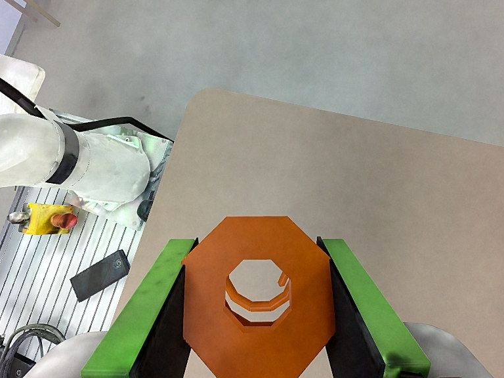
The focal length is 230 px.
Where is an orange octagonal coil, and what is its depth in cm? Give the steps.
Location: (209, 338)
Edge pixels: (184, 298), (332, 296)
Apparent size = √((332 − 184)² + (298 − 296)²) = 148 px
True size ≈ 3.5 cm
Depth = focal length × true size / apparent size = 230 × 3.5 / 148 = 5.4 cm
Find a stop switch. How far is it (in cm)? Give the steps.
Location: (35, 220)
Edge pixels: (42, 204), (42, 234)
Apparent size = 234 − 204 = 30 px
True size ≈ 7.1 cm
Depth = focal length × true size / apparent size = 230 × 7.1 / 30 = 54.4 cm
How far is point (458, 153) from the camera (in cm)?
31.3
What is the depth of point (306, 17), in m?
1.375
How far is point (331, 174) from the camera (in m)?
0.346
